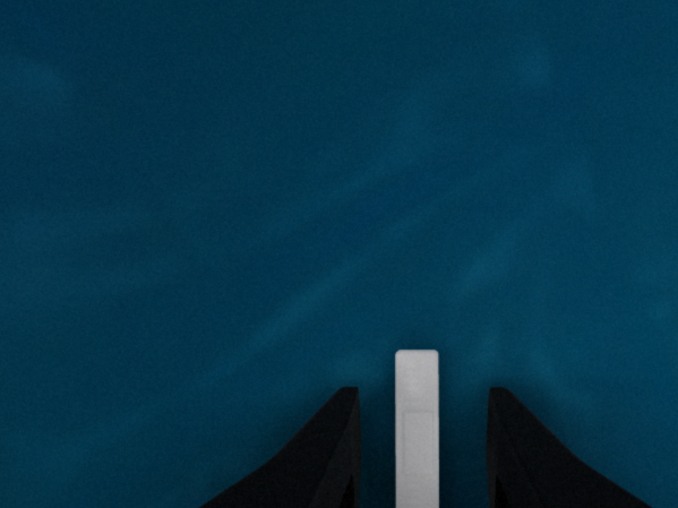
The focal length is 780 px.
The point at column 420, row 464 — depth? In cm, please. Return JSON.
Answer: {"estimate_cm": 12.6}
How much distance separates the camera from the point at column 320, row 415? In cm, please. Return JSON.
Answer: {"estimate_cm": 11.1}
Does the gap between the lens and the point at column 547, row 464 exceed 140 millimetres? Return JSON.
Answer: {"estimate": false}
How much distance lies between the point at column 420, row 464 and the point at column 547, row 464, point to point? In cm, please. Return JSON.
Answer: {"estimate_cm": 3.9}
